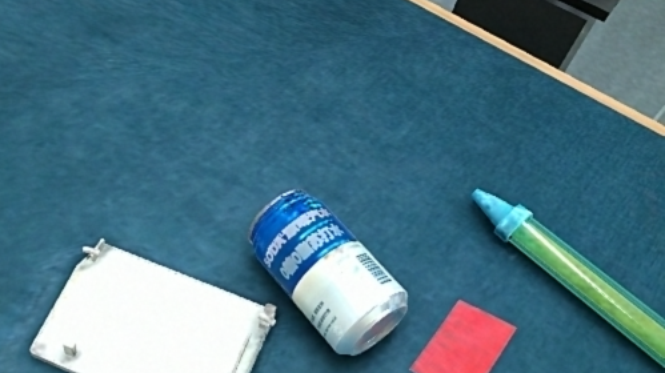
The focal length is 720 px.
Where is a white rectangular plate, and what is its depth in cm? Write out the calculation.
Pixel: (140, 351)
Opposite edges: (61, 293), (250, 371)
Size in the image = sqrt((250 - 61)^2 + (371 - 293)^2) = 204 px
True size: about 14.9 cm
Depth = focal length * true size / size in the image = 720 * 14.9 / 204 = 52.6 cm
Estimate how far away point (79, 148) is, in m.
0.61
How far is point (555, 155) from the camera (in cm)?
64.9
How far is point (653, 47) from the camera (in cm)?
192.3
